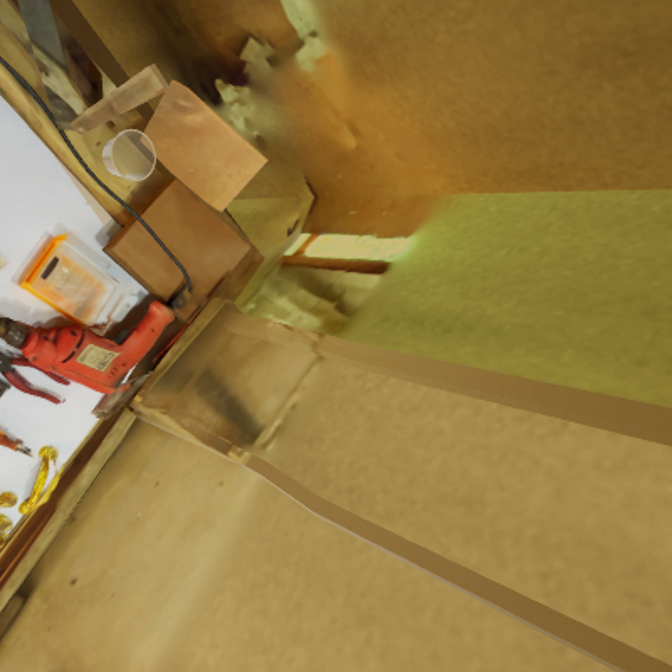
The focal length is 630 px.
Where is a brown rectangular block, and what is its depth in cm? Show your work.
Position in the image: (180, 234)
Endpoints: (144, 287), (212, 211)
Size in pixels = √((212 - 144)² + (287 - 211)²) = 102 px
Physical size ≈ 18.7 cm
Distance from the camera = focal length × physical size / size in pixels = 630 × 18.7 / 102 = 115.5 cm
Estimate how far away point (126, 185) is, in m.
1.042
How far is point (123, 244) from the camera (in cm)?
102.9
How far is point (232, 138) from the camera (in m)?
0.949
